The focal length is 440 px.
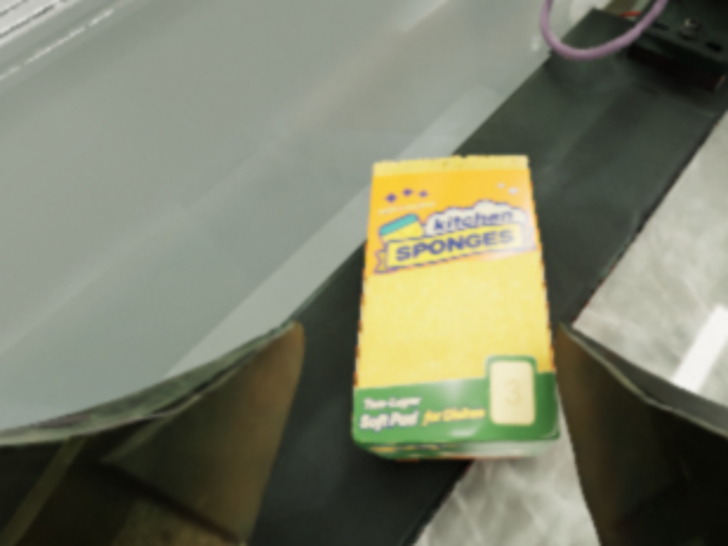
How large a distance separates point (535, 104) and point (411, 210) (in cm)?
16.1

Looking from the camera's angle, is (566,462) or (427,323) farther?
(566,462)

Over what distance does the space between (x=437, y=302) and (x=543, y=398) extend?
5.1 cm

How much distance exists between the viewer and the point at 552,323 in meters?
0.216

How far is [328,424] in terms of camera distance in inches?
8.80

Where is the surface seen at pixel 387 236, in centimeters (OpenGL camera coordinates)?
(1.3, 1.5, -18.5)

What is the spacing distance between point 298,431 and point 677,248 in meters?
0.222

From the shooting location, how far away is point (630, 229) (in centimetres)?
22.7

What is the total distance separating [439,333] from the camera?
0.160 metres

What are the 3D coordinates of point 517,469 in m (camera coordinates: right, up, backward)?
(0.072, -0.089, -0.193)

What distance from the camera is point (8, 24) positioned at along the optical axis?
449mm

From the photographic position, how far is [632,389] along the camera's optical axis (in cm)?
8.2

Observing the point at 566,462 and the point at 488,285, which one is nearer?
the point at 488,285

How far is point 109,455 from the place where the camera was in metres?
0.074

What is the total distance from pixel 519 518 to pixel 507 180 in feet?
0.484

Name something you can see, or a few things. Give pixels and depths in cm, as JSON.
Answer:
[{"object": "cleaning sponge pack", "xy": [477, 375], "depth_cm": 15.1}]

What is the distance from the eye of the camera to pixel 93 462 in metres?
0.071
